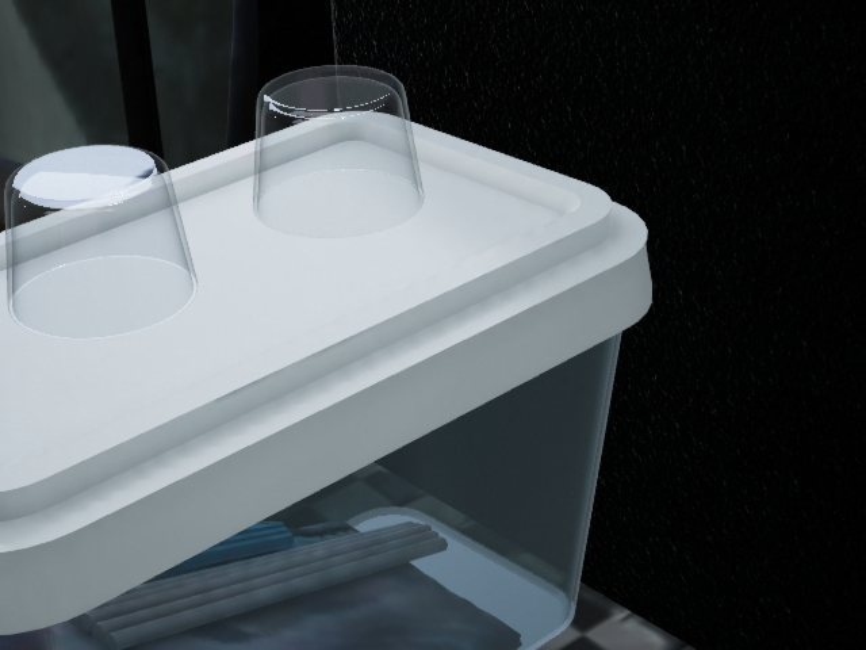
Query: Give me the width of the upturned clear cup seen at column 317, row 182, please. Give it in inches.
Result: 2.9 inches.
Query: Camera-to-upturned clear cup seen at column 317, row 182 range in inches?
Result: 31.4 inches.
